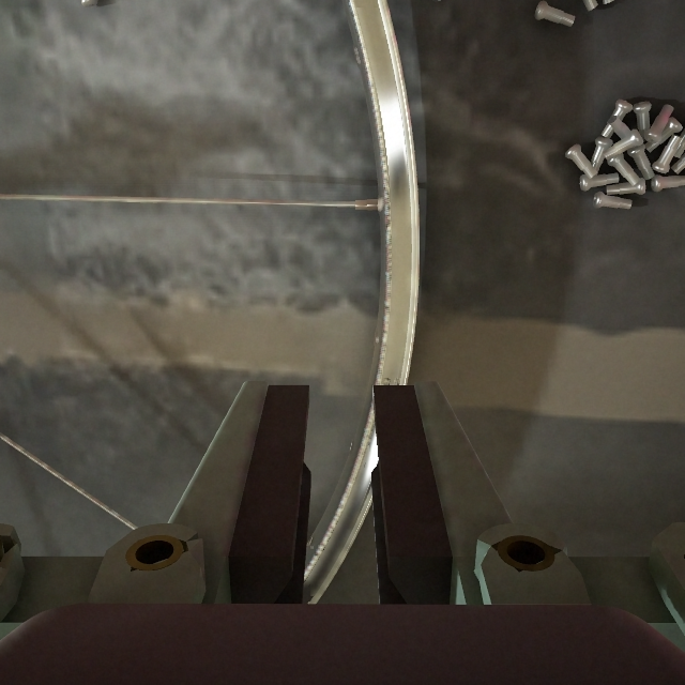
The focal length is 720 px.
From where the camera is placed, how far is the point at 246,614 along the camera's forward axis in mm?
24

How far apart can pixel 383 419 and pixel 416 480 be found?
0.019 metres

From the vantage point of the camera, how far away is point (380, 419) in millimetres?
118

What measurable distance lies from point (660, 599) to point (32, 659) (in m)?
0.073

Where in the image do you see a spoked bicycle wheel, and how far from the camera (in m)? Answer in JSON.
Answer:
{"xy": [332, 533], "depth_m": 0.311}

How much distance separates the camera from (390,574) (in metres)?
0.086

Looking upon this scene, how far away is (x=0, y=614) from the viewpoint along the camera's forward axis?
72 millimetres

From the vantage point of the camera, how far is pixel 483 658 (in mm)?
20

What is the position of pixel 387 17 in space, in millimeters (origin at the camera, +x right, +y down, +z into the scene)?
(15, -105, 232)

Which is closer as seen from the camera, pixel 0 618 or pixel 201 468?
pixel 0 618

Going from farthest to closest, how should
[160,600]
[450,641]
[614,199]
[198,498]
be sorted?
[614,199]
[198,498]
[160,600]
[450,641]

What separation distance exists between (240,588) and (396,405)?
0.047 meters

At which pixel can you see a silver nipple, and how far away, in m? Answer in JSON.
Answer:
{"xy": [638, 139], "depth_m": 0.254}

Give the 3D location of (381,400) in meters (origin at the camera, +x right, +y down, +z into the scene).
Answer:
(0.007, 0.010, 0.125)

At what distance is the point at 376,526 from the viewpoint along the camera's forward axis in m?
0.121

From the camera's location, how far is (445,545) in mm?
87

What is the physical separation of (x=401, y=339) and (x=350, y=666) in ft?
0.842

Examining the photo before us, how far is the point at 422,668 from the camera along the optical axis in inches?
0.76

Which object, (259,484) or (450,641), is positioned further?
(259,484)
